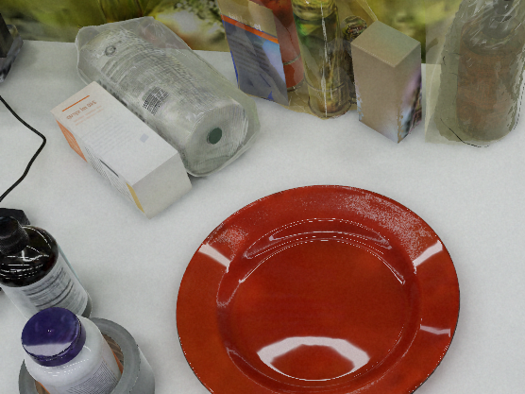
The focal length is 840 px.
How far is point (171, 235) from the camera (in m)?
0.837
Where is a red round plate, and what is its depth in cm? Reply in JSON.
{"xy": [346, 333], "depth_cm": 76.2}
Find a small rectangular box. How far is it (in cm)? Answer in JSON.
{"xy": [396, 56], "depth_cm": 79.6}
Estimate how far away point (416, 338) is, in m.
0.742
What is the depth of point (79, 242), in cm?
83.9
